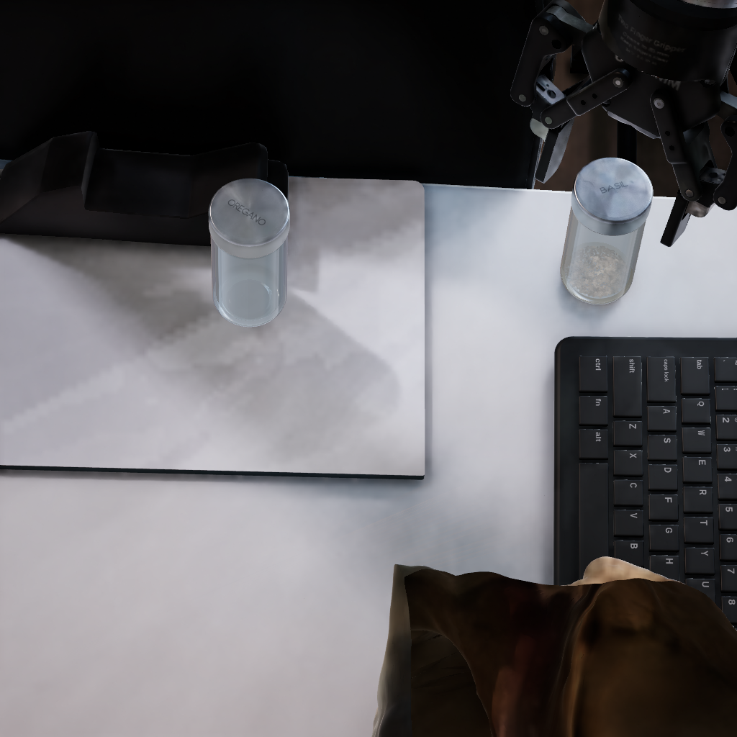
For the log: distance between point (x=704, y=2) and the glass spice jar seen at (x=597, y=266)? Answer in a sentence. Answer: The direct distance between point (x=704, y=2) and the glass spice jar seen at (x=597, y=266) works out to 0.7 ft.
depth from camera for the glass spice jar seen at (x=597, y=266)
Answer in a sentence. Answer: The camera sees the glass spice jar seen at (x=597, y=266) at a depth of 5.0 ft.
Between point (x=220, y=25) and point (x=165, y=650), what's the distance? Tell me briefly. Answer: The distance separating point (x=220, y=25) and point (x=165, y=650) is roughly 1.2 ft.
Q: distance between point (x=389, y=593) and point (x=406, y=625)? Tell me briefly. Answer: Point (x=389, y=593) and point (x=406, y=625) sit about 0.5 ft from each other.
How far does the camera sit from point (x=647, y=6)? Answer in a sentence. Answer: Seen from the camera, point (x=647, y=6) lies at a depth of 4.5 ft.
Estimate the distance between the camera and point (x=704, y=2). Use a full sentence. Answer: The distance between the camera and point (x=704, y=2) comes out to 4.5 ft.
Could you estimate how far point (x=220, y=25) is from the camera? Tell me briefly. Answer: The z-distance from the camera to point (x=220, y=25) is 5.0 ft.
